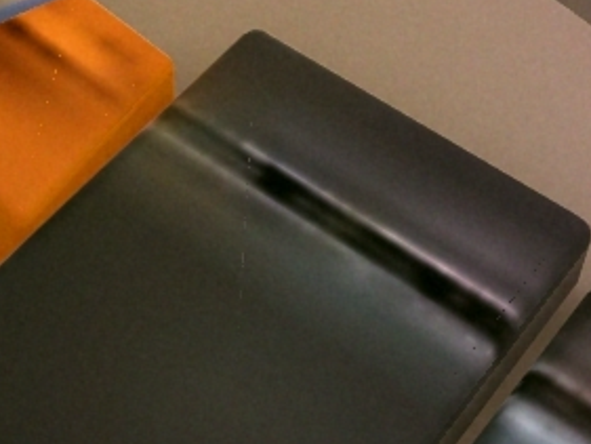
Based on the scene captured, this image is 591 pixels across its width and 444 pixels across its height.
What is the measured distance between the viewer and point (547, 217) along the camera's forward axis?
44.6cm

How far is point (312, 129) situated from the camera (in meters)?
0.464

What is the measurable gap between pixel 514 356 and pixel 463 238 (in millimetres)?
36

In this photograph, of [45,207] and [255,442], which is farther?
[45,207]

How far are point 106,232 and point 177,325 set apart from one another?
3.8cm

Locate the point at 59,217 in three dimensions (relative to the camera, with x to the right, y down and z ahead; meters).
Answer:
(-0.067, -0.001, 0.439)

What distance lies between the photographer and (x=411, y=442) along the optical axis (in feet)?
1.306

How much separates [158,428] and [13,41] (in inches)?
5.66

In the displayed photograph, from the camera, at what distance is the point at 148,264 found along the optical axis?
429 mm

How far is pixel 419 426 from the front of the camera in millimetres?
401

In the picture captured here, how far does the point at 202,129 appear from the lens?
0.462 metres

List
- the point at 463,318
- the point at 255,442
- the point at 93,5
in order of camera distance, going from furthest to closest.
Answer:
the point at 93,5 > the point at 463,318 > the point at 255,442

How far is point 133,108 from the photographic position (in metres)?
0.464

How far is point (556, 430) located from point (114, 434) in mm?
118

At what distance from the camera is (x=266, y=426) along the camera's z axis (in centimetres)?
39.9

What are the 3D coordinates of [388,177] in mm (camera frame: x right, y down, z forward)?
(27, -13, 453)

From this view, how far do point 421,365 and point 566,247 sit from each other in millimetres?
59

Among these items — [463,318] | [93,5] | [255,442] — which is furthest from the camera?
[93,5]

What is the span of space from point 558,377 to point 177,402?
106mm

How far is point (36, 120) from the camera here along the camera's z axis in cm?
45.6

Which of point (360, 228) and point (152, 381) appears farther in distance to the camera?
point (360, 228)

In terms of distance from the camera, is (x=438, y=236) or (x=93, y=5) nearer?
(x=438, y=236)

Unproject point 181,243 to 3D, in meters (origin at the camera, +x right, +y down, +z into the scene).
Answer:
(-0.032, 0.006, 0.435)
